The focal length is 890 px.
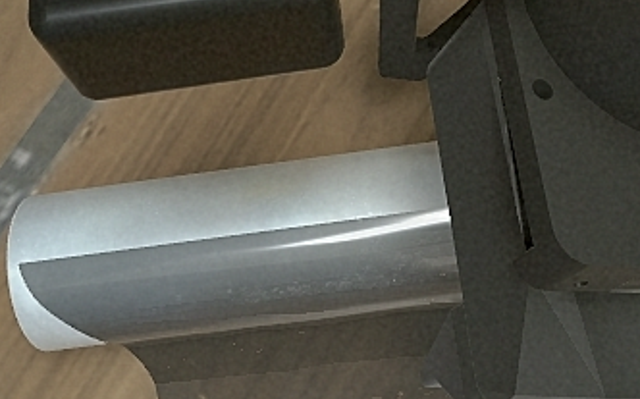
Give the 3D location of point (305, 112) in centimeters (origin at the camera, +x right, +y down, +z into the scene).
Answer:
(-0.5, -2.9, 30.1)

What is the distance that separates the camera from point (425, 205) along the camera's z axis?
0.233m

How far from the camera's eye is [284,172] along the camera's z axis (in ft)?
0.809

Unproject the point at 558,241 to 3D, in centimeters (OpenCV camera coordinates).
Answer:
(3.7, 0.6, 13.5)

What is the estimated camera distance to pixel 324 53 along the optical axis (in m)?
0.129

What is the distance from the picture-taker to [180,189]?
248 millimetres

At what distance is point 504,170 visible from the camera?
0.501 feet

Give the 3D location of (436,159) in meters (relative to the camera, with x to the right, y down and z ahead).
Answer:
(0.032, -0.011, 0.240)

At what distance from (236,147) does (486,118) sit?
0.154 meters

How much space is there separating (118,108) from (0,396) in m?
0.101

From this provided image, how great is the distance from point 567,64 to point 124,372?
0.584 ft

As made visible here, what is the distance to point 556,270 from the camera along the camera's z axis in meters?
0.140

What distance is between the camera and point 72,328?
248mm

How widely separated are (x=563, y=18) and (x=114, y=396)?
0.185 meters

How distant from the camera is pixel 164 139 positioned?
0.304 m

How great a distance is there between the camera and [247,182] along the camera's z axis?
0.246 m
